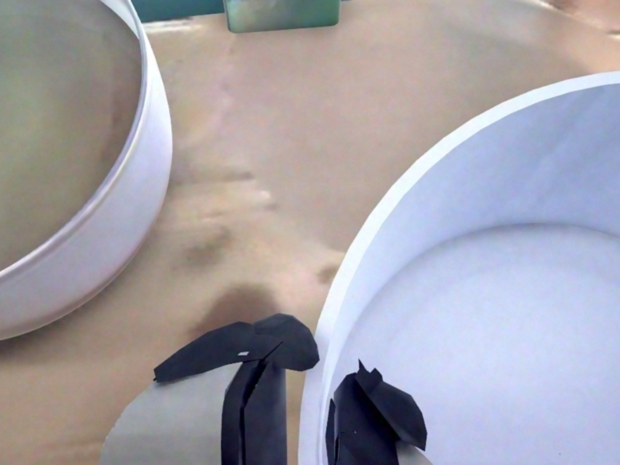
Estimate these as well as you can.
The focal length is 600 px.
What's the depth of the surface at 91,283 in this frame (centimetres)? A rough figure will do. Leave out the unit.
23
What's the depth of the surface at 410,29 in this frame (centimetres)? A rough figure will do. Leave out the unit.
33
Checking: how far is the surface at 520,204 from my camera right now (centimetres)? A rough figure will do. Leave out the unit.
18
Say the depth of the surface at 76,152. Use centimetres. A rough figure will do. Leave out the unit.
23
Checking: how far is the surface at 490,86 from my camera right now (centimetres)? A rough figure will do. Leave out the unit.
31
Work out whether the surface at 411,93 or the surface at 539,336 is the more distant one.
surface at 411,93
